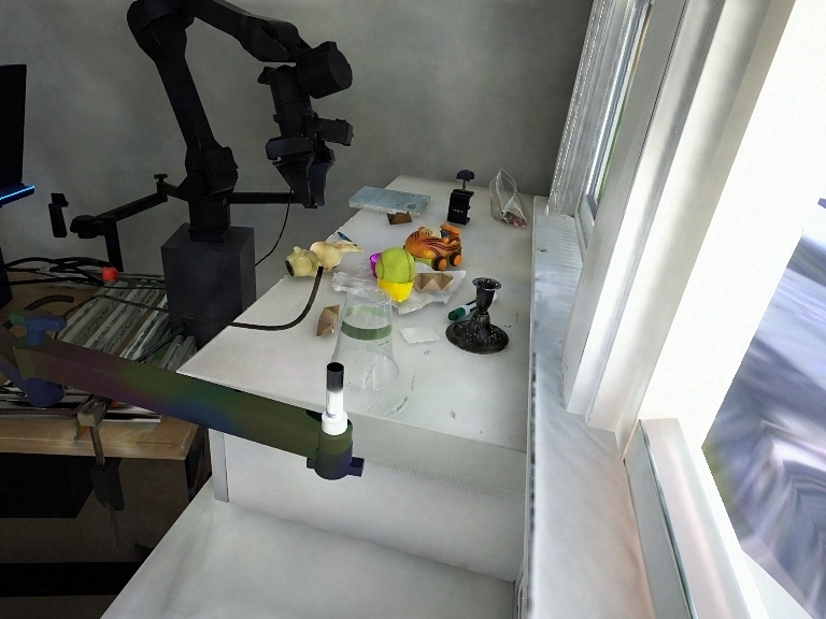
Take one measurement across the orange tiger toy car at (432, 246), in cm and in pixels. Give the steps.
Actual span ≈ 7.9 cm
Opposite edges: (431, 226), (434, 267)
Span in the image = √((434 - 431)² + (267 - 226)²) = 41 px
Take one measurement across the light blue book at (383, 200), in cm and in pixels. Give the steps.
Actual span ≈ 18.7 cm
Opposite edges: (353, 195), (425, 207)
Span in the image = √((425 - 353)² + (207 - 195)²) = 73 px
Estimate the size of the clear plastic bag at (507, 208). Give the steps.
Actual span ≈ 13.4 cm
Opposite edges: (492, 178), (517, 227)
Span in the image = √((517 - 492)² + (227 - 178)²) = 55 px
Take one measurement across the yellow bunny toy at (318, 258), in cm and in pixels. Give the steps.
Actual span ≈ 13.6 cm
Opposite edges: (286, 265), (363, 250)
Span in the image = √((363 - 286)² + (265 - 250)²) = 78 px
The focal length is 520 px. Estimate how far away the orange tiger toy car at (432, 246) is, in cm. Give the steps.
Depth = focal length · actual span / span in the image = 520 · 7.9 / 41 = 100.2 cm
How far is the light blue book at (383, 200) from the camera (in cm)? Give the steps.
Depth = focal length · actual span / span in the image = 520 · 18.7 / 73 = 133.2 cm
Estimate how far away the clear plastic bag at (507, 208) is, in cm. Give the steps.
Depth = focal length · actual span / span in the image = 520 · 13.4 / 55 = 126.7 cm
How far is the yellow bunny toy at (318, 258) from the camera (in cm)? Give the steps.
Depth = focal length · actual span / span in the image = 520 · 13.6 / 78 = 90.7 cm
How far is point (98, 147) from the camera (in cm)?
182.7
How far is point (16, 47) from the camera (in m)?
1.735
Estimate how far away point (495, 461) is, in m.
0.588
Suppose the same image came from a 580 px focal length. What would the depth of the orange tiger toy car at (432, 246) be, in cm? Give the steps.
Depth = focal length · actual span / span in the image = 580 · 7.9 / 41 = 111.8 cm
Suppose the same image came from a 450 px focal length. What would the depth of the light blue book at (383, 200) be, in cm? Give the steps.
Depth = focal length · actual span / span in the image = 450 · 18.7 / 73 = 115.3 cm
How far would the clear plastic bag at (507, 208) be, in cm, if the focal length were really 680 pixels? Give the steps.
Depth = focal length · actual span / span in the image = 680 · 13.4 / 55 = 165.7 cm
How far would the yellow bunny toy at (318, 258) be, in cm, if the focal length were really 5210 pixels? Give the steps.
Depth = focal length · actual span / span in the image = 5210 · 13.6 / 78 = 908.4 cm
